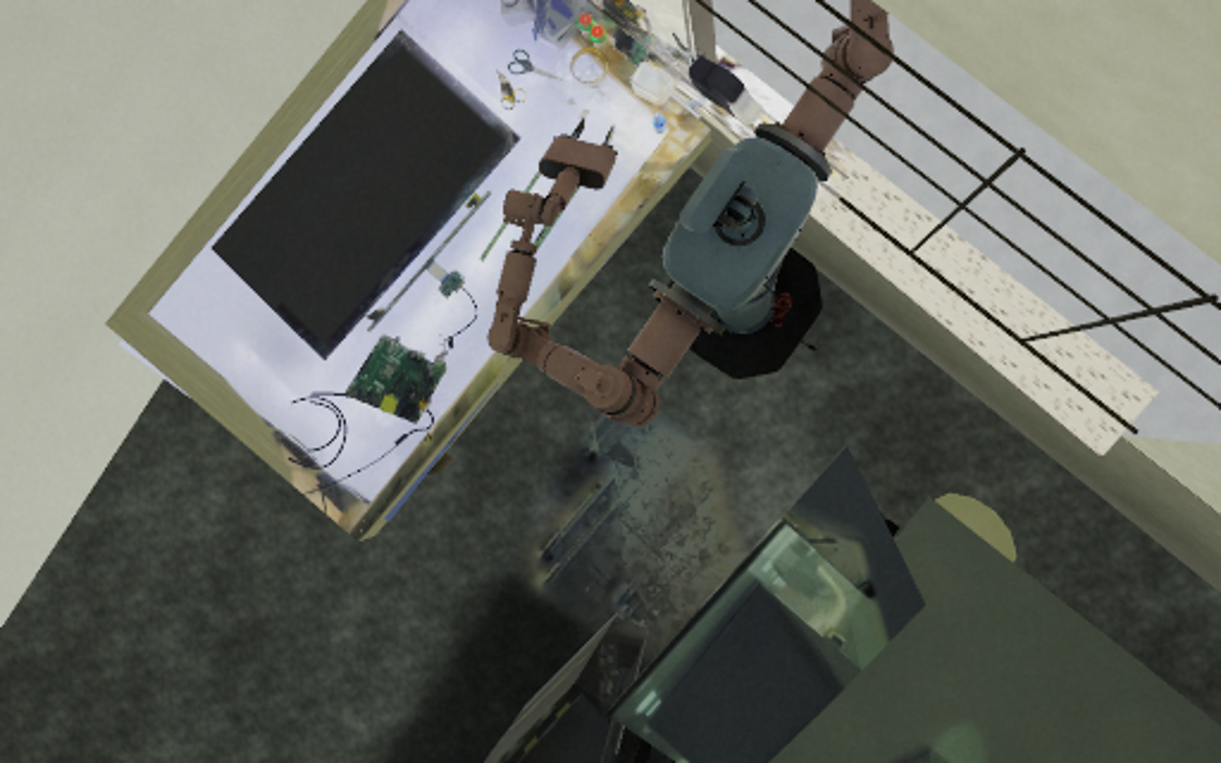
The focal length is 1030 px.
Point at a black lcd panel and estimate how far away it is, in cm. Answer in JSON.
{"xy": [408, 184], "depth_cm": 246.8}
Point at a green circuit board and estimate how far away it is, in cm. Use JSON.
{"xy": [385, 382], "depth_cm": 245.6}
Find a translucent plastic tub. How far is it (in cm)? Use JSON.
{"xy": [652, 79], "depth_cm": 231.6}
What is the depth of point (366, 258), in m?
2.479
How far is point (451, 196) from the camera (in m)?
2.454
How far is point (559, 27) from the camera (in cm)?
238.3
